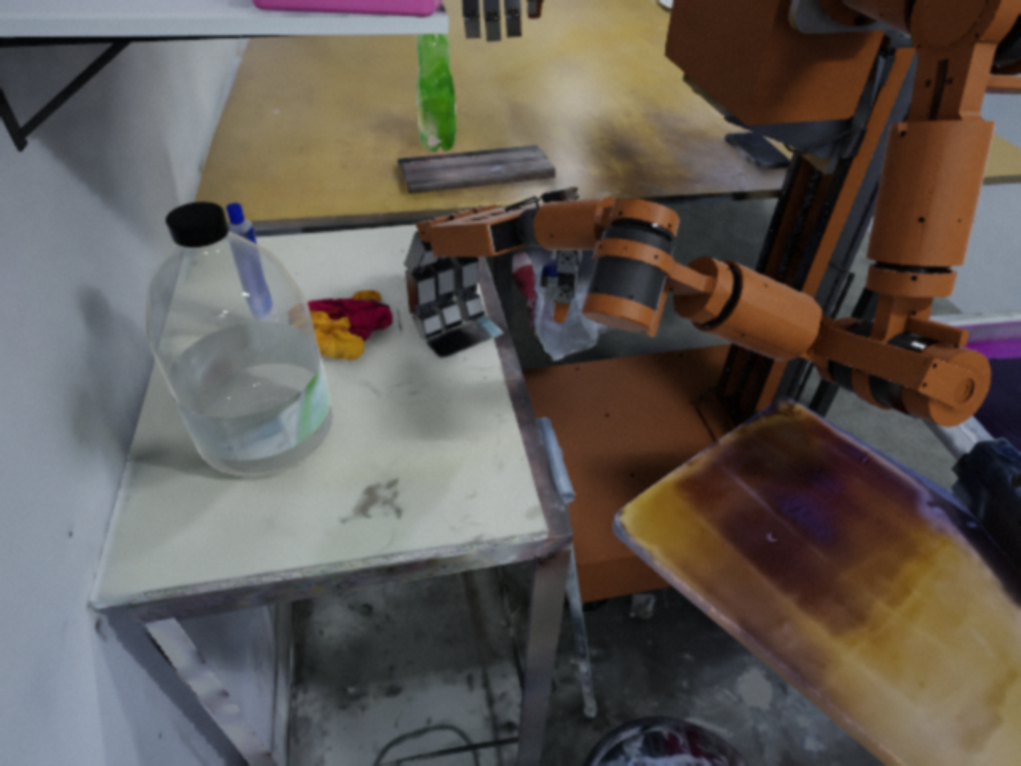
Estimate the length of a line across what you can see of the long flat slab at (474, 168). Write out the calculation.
Actual size ≈ 28.6 cm
Endpoints: (402, 176), (550, 161)
Apparent size = √((550 - 402)² + (176 - 161)²) = 149 px
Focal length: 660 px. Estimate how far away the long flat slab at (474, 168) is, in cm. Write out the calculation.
Distance = focal length · actual size / apparent size = 660 · 28.6 / 149 = 126.7 cm
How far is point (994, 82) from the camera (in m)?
0.575
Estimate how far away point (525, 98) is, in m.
1.569
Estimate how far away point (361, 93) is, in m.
1.570
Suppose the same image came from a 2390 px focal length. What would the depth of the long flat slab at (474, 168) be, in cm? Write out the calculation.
Distance = focal length · actual size / apparent size = 2390 · 28.6 / 149 = 458.8 cm
